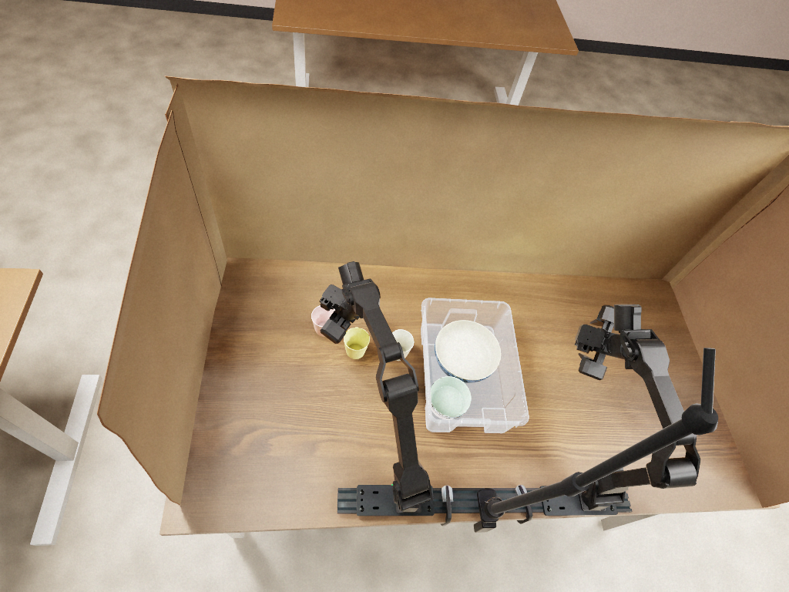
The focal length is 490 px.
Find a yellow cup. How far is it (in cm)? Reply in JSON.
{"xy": [356, 351], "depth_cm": 143.6}
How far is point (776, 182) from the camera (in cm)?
138.6
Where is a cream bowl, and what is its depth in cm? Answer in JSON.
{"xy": [468, 351], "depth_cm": 153.4}
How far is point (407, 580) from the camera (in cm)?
185.2
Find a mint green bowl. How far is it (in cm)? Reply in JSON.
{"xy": [454, 395], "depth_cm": 144.8}
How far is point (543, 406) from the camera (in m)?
1.495
